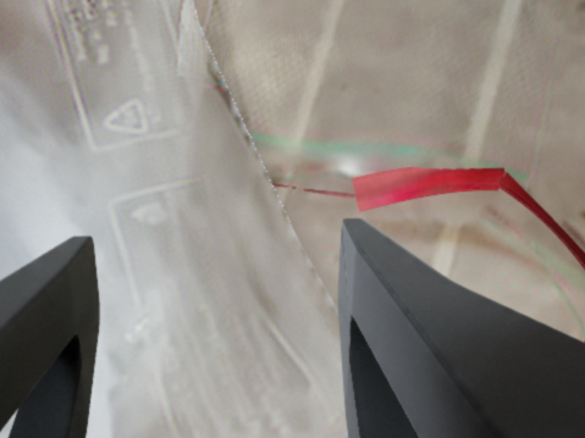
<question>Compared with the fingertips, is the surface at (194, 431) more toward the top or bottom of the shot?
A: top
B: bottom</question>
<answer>B</answer>
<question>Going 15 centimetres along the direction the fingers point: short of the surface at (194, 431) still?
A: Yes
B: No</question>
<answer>B</answer>
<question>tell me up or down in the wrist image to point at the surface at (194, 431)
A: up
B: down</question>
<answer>B</answer>
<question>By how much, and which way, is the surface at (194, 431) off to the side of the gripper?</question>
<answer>left by 1.0 centimetres</answer>
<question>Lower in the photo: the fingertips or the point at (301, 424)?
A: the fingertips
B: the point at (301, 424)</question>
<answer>B</answer>
